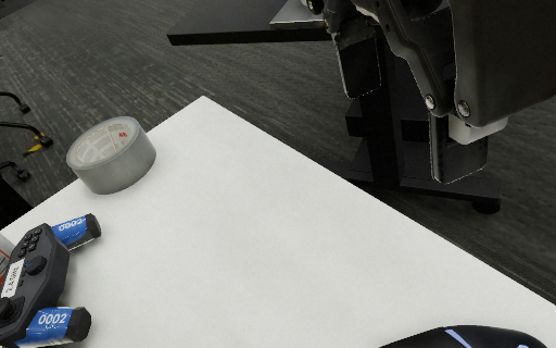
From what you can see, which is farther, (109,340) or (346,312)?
(109,340)

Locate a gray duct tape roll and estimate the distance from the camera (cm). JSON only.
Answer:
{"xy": [114, 161], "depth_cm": 51.5}

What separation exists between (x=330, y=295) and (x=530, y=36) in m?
0.28

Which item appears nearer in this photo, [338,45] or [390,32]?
[390,32]

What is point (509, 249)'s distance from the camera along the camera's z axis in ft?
3.66

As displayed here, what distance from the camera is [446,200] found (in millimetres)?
1283

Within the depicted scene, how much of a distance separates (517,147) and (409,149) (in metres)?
0.35

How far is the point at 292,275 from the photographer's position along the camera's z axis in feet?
1.24

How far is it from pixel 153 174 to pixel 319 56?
171.8cm

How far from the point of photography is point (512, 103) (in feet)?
0.40

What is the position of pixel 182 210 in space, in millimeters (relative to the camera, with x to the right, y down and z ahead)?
(-109, 42, 482)

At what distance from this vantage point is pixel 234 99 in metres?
2.05

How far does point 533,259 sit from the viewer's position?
42.51 inches

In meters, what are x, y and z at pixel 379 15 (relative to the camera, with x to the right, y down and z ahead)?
(0.036, -0.057, 0.150)

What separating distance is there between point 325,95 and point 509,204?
0.91 meters

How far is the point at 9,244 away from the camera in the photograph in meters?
0.46

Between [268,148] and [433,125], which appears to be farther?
[268,148]

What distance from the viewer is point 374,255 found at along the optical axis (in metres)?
0.37
